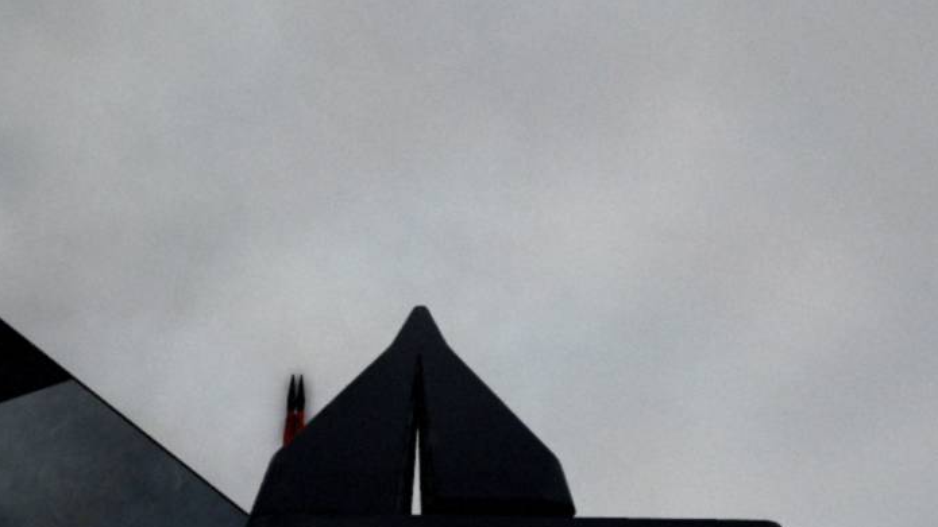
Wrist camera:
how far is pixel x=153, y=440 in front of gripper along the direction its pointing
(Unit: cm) Close to 4 centimetres.
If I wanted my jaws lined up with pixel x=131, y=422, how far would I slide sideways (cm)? Just about 24 centimetres to the left.
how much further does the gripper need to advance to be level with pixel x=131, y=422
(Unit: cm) Around 5 centimetres forward.
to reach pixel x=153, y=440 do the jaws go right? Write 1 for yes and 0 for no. 0
